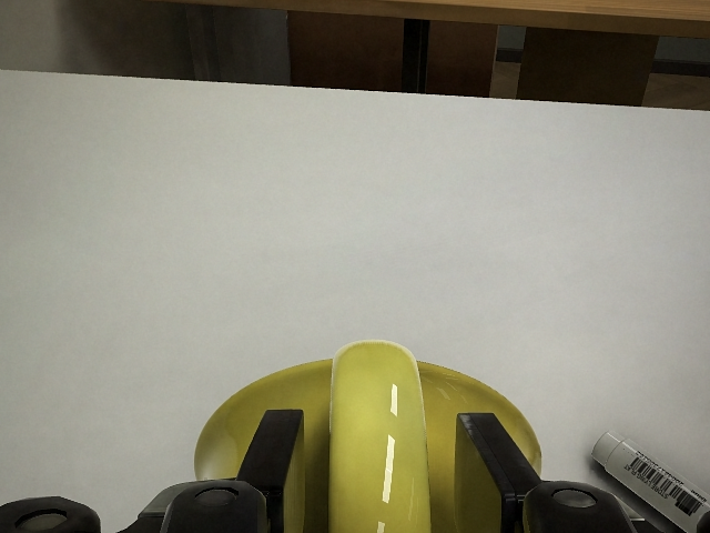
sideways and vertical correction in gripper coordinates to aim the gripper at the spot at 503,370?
Right: 0.060 m / down: 0.025 m.
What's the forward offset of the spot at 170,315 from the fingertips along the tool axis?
About 0.194 m.
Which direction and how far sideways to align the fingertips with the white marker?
Right: 0.091 m.
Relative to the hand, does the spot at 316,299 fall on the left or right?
Left.
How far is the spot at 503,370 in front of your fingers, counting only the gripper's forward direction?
About 0.164 m.
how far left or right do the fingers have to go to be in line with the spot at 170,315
Left: 0.094 m.
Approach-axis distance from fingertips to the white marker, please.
About 0.106 m.
